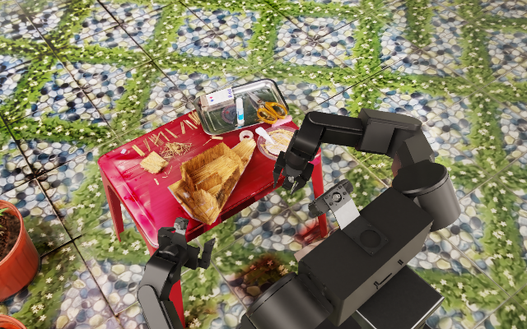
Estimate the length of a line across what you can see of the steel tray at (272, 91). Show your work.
Actual size ≈ 30.9 cm
Edges: (199, 117), (282, 95)
Size in pixels = sqrt((282 - 199)^2 + (117 - 95)^2) = 86 px
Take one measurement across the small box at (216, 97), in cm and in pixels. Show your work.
Actual size ≈ 11.8 cm
Edges: (200, 102), (232, 94)
Size in pixels = sqrt((232 - 200)^2 + (102 - 94)^2) = 33 px
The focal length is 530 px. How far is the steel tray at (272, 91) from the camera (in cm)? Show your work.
Distance = focal length * actual size / size in pixels = 530 * 30.9 / 86 = 190.4 cm
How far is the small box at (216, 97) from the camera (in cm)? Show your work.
Distance = focal length * actual size / size in pixels = 530 * 11.8 / 33 = 189.5 cm
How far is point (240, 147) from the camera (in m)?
1.76
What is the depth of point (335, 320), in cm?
100.2
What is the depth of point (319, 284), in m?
0.96
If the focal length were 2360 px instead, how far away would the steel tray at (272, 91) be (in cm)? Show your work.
Distance = focal length * actual size / size in pixels = 2360 * 30.9 / 86 = 848.0 cm
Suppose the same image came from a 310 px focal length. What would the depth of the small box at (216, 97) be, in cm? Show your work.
Distance = focal length * actual size / size in pixels = 310 * 11.8 / 33 = 110.8 cm
